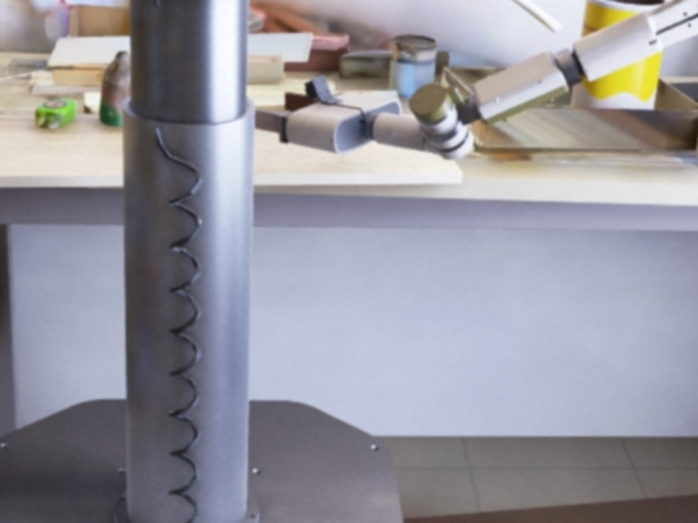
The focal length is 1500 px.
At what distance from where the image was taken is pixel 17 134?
2.124m

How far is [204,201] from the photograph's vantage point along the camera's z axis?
1.744m

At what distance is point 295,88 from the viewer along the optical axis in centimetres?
236.6

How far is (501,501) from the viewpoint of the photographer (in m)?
2.753

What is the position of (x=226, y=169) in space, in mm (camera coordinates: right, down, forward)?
(-143, -107, 1742)

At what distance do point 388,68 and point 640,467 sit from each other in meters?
0.940

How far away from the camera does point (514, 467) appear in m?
2.864

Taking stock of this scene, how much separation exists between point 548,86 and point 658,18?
0.154m

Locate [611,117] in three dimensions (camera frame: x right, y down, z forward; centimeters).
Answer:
(39.1, -21.4, 222.4)

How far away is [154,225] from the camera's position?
175.9 centimetres

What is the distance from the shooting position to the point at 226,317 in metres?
1.822

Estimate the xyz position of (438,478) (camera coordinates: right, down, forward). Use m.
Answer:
(0.168, 0.406, 2.817)

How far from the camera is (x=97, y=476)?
6.830ft

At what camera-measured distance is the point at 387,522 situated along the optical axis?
201.2 cm

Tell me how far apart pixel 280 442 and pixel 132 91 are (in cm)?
66.1
